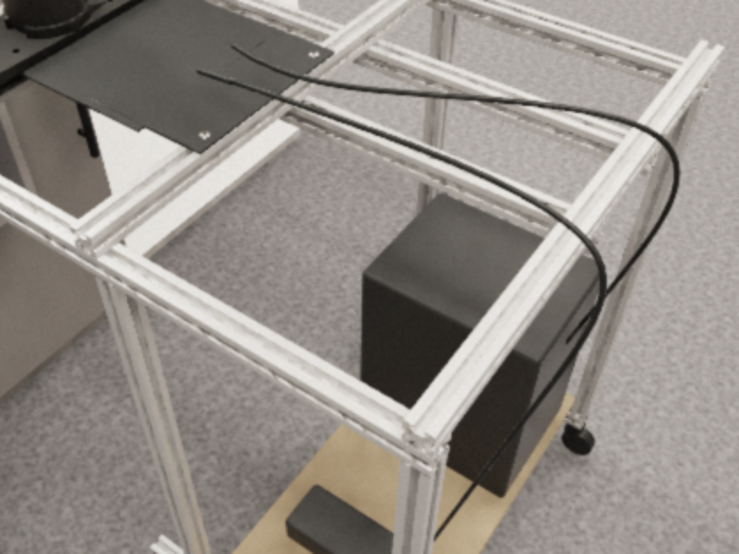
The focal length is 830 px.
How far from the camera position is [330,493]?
93.4 centimetres

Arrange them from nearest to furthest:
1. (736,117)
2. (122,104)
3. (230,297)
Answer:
(122,104) → (230,297) → (736,117)

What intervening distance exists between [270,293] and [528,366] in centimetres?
60.0

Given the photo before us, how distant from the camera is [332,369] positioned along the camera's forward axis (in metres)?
0.481

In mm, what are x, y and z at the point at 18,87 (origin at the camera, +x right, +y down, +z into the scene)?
(-284, -153, 662)

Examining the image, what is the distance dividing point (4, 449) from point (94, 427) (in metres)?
0.119

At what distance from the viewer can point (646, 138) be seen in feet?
1.982

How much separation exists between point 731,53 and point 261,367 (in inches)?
65.04

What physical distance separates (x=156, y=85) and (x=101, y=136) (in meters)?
0.536

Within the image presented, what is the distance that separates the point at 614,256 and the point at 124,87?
95.7 cm

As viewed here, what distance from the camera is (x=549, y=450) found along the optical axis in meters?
1.120

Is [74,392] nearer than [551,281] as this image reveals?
No

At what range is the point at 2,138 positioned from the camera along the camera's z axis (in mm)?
940

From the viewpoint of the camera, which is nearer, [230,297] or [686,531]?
[686,531]

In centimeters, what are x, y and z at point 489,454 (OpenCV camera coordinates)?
(13.3, 19.7, 92.5)

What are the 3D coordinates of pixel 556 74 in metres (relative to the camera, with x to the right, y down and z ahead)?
(0.391, -0.423, 1.744)

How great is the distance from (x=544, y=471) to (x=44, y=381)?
708mm

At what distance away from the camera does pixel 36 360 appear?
1.152m

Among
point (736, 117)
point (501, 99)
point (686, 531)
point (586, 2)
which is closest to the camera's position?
point (501, 99)

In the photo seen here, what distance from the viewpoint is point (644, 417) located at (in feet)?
3.807

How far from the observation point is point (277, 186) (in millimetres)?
1484

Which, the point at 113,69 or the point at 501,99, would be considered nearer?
the point at 501,99

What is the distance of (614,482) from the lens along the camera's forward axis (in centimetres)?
108.9
